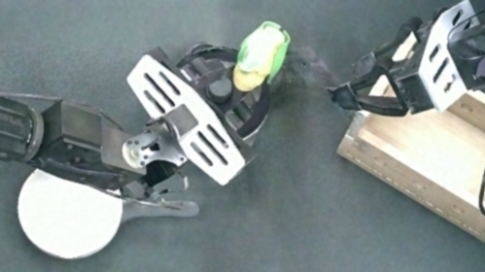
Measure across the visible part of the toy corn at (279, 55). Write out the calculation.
Physical span ≈ 4.8 cm
Edges: (272, 77), (287, 33)
Span in the image = √((287 - 272)² + (77 - 33)²) = 46 px
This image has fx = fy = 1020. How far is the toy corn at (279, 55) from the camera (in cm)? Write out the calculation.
Depth = focal length × physical span / span in the image = 1020 × 4.8 / 46 = 106.4 cm
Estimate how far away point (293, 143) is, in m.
1.228
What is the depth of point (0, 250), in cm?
117.7
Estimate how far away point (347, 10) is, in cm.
128.1
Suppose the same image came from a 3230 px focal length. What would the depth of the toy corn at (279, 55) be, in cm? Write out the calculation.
Depth = focal length × physical span / span in the image = 3230 × 4.8 / 46 = 337.0 cm
